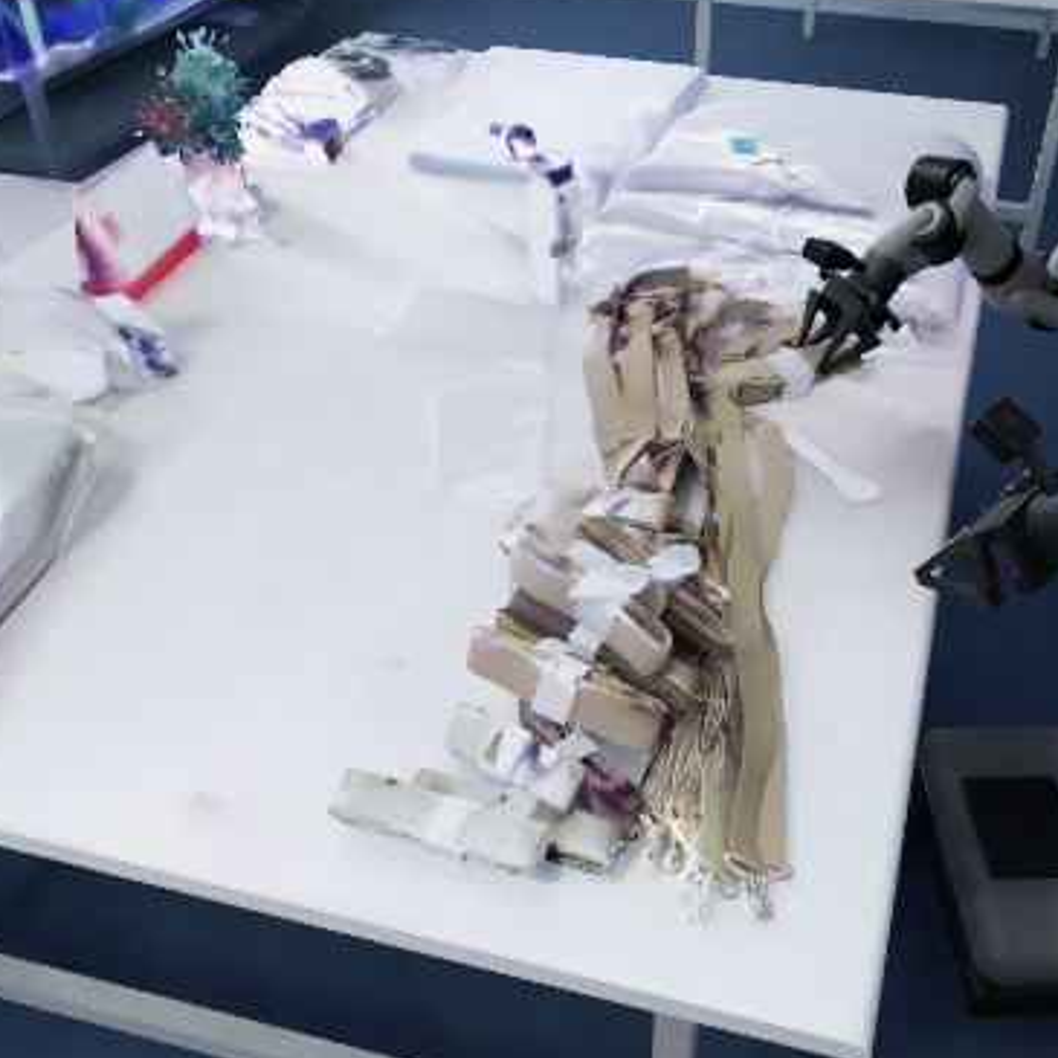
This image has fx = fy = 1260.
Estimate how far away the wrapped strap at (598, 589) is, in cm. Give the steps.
Physical span ~ 18.2 cm
Edges: (519, 531), (671, 642)
Apparent span = sqrt((671 - 519)**2 + (642 - 531)**2) = 188 px
Depth = focal length * physical span / apparent span = 1260 * 18.2 / 188 = 122.0 cm
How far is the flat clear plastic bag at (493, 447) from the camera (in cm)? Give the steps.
Physical span ~ 15.2 cm
Edges: (431, 447), (550, 447)
Apparent span = 550 - 431 = 119 px
Depth = focal length * physical span / apparent span = 1260 * 15.2 / 119 = 160.9 cm
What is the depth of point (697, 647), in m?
1.268
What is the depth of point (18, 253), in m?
2.039
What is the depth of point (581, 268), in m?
1.905
